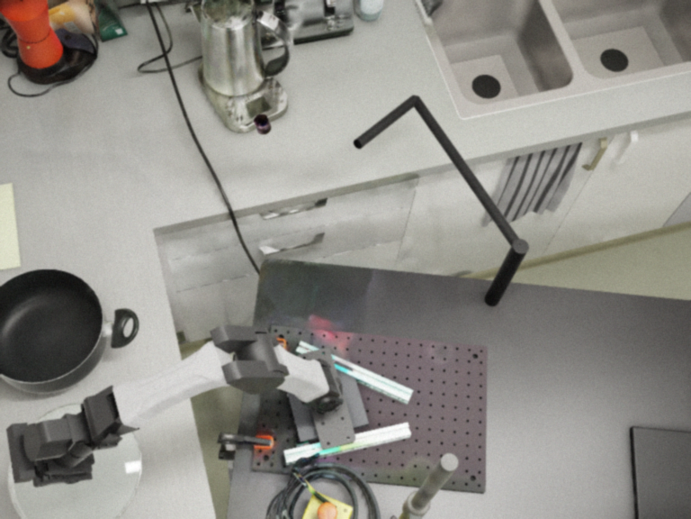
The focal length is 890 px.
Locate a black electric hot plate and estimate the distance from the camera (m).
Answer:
[84,51], 2.138 m

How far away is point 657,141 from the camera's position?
2380 millimetres

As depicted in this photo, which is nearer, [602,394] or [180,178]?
[602,394]

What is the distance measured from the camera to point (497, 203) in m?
2.399

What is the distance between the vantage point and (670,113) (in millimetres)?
2201

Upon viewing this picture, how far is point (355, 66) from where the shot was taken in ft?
7.227

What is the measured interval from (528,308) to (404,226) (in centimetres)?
57.1

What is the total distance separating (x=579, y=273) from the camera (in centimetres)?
302.1

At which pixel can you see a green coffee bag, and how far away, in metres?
(104,8), 2.087 metres

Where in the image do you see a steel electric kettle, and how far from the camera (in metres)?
(232, 72), 2.029 metres

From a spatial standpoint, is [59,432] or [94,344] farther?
[94,344]

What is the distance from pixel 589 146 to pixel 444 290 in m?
0.654

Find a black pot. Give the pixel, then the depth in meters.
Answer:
(46, 330), 1.852 meters

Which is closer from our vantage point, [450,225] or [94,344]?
[94,344]

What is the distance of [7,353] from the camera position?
5.984 feet

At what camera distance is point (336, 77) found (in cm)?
218.4

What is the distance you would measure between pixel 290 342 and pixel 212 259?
499mm

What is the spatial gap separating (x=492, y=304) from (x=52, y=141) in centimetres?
107.0

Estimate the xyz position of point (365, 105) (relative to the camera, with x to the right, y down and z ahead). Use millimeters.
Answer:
(49, -372, 2153)

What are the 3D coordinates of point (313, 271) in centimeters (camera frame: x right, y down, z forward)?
(-6.9, 2.6, 193.2)

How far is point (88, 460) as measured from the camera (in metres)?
1.519
